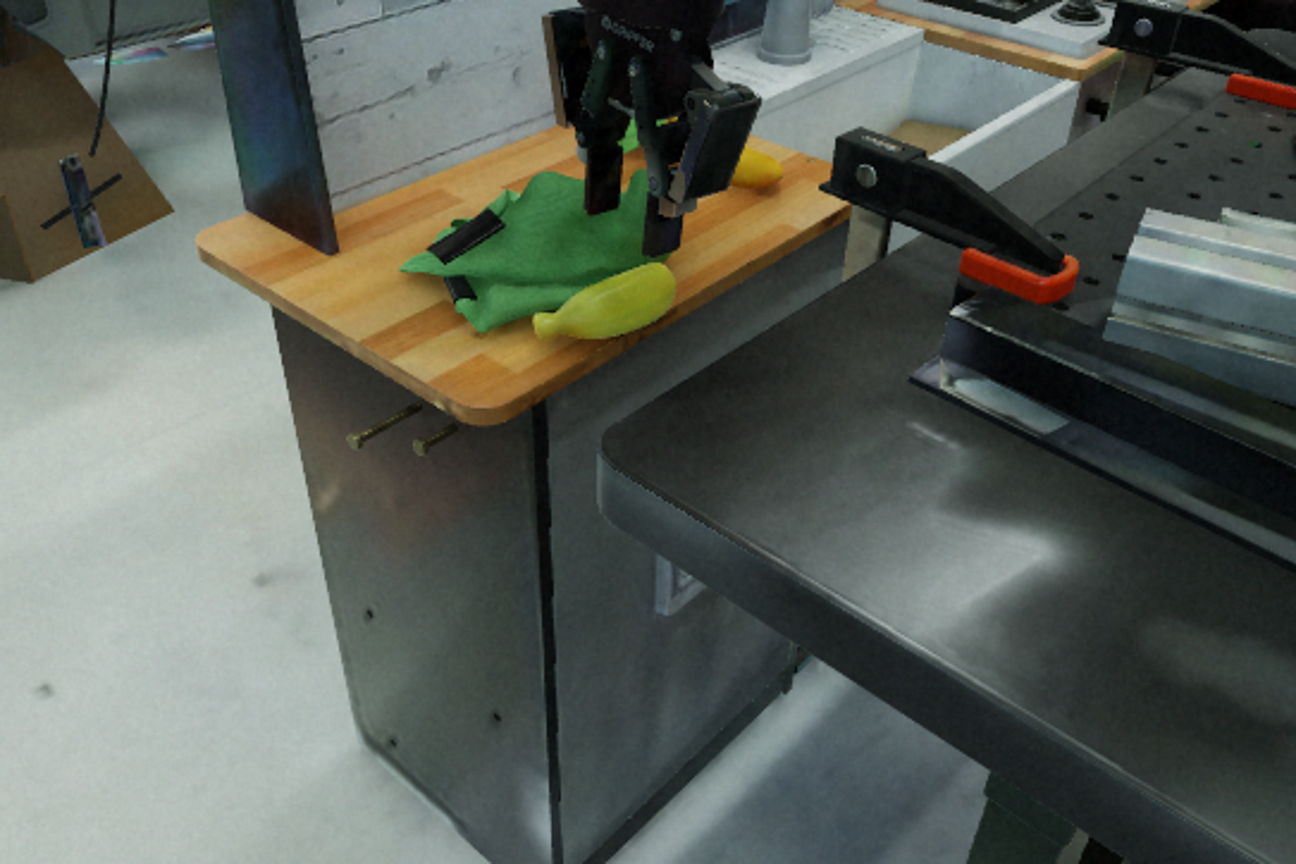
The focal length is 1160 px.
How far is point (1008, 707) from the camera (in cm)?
29.0
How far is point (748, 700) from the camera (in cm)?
111.9
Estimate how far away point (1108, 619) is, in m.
0.32
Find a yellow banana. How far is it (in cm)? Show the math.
Location: (640, 292)
Edges: (537, 336), (675, 283)
Apparent size = √((675 − 537)² + (336 − 283)²) = 148 px
True size ≈ 8.8 cm
Distance = focal length × true size ÷ apparent size = 1160 × 8.8 ÷ 148 = 69.0 cm
